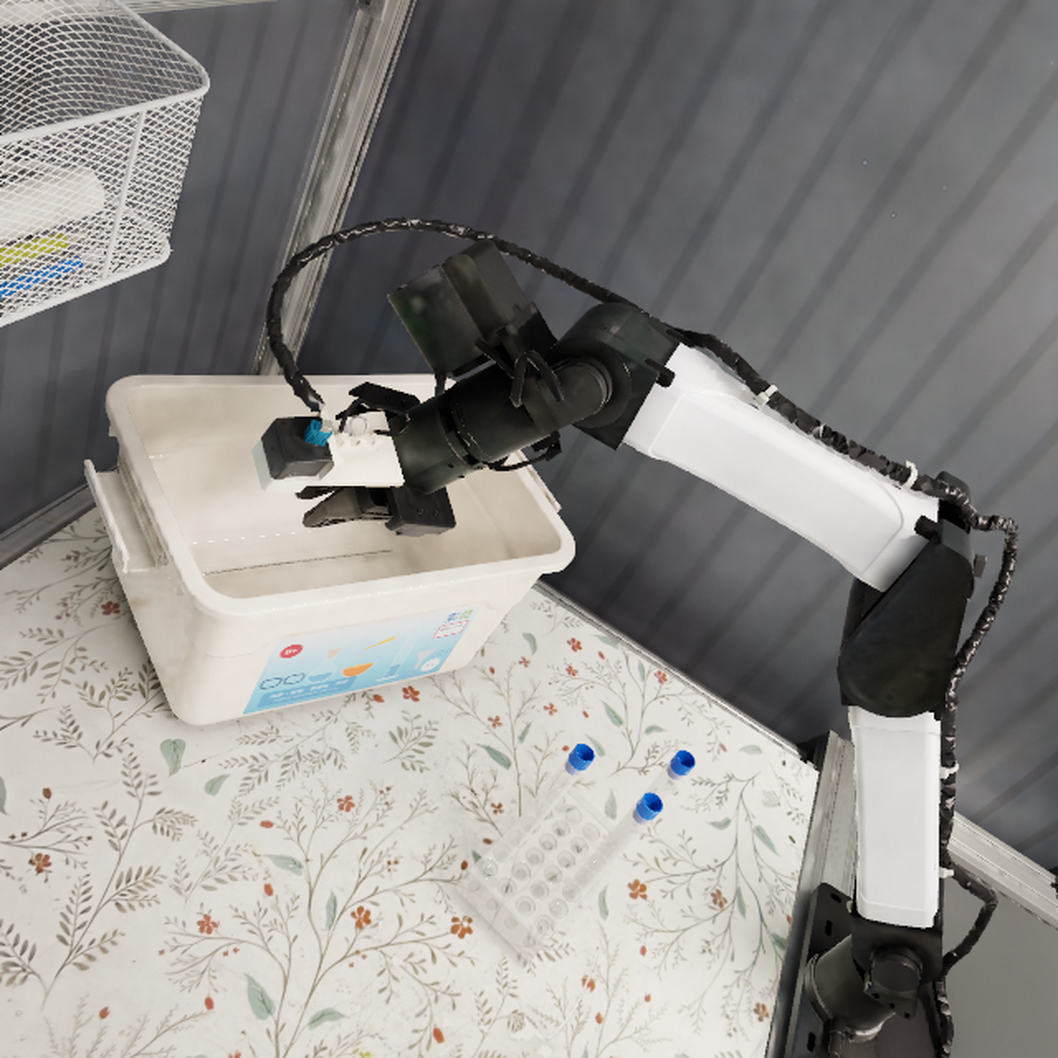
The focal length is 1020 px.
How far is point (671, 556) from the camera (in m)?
1.049
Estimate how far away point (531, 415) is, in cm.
60.9
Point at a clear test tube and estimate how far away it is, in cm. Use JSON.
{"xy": [620, 837], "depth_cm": 70.8}
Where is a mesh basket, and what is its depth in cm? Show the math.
Pixel: (164, 253)
Edge pixels: (104, 5), (104, 285)
Size in pixels = 285 - 5 = 280 px
True size ≈ 14.8 cm
Distance from the camera = focal length * true size / size in pixels = 1020 * 14.8 / 280 = 53.9 cm
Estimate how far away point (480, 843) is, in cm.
80.9
